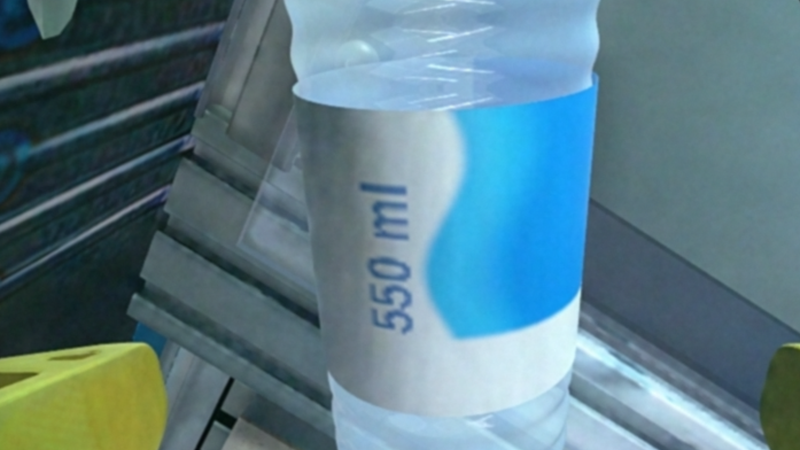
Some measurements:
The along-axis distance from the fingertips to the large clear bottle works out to 3 cm.
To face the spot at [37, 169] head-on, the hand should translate 9 cm left and 2 cm up.
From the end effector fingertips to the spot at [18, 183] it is 10 cm.
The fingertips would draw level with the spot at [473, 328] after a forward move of 3 cm.
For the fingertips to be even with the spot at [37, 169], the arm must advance 5 cm.
